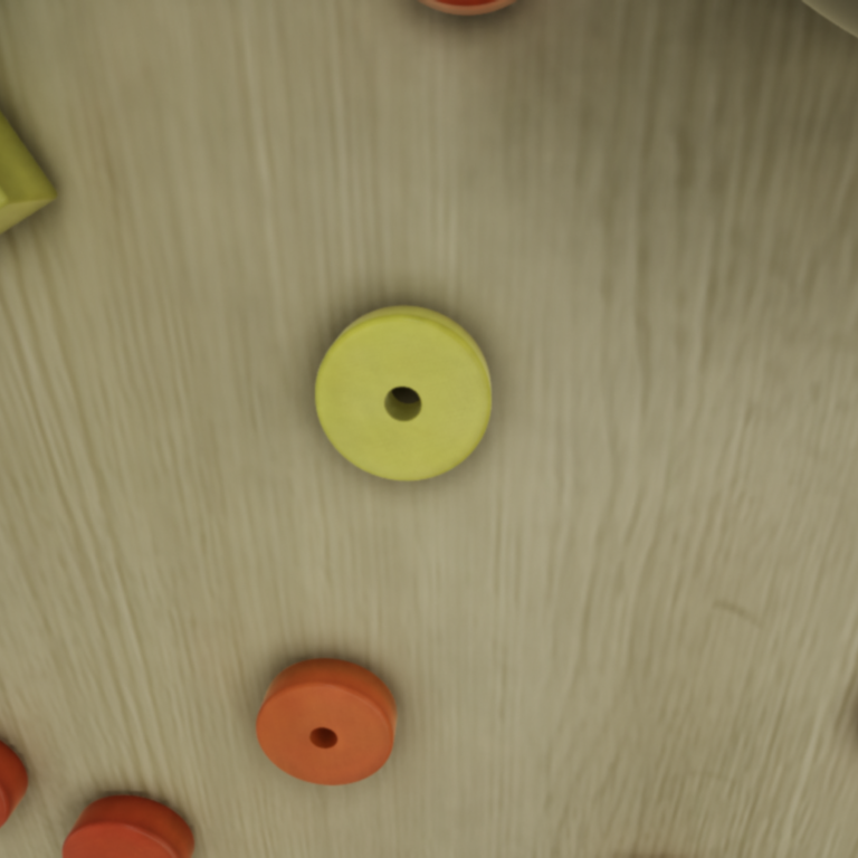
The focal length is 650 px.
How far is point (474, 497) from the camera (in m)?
0.155
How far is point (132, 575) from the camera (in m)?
0.168
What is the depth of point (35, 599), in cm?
17.2
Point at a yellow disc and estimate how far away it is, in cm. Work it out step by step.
Pixel: (399, 449)
Opposite edges: (315, 392), (491, 392)
Apparent size = 491 - 315 = 176 px
Physical size ≈ 3.6 cm
Depth = focal length · physical size / apparent size = 650 · 3.6 / 176 = 13.3 cm
